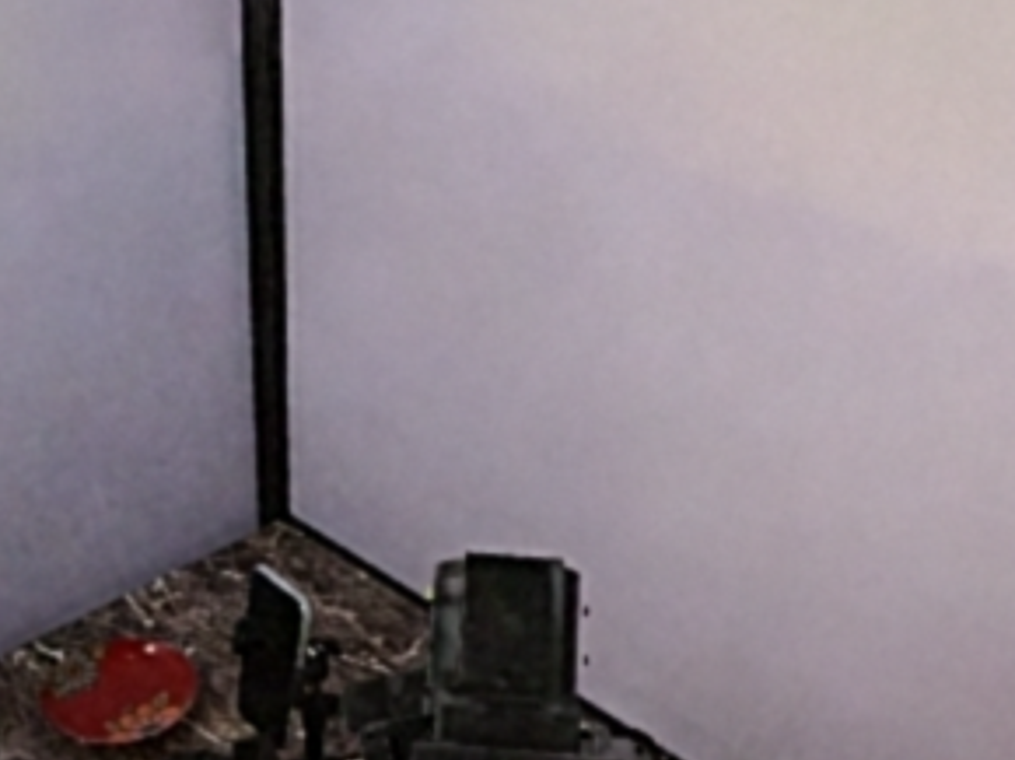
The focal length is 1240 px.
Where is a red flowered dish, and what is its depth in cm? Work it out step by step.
Pixel: (78, 688)
Edge pixels: (39, 691), (195, 691)
Size in pixels = 195 − 39 = 156 px
Real size ≈ 15.5 cm
Depth = focal length × real size / size in pixels = 1240 × 15.5 / 156 = 123.2 cm
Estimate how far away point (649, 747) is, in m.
0.555
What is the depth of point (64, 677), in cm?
126.6
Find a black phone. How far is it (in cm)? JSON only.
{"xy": [288, 628], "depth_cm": 96.8}
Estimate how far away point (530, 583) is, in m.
0.440
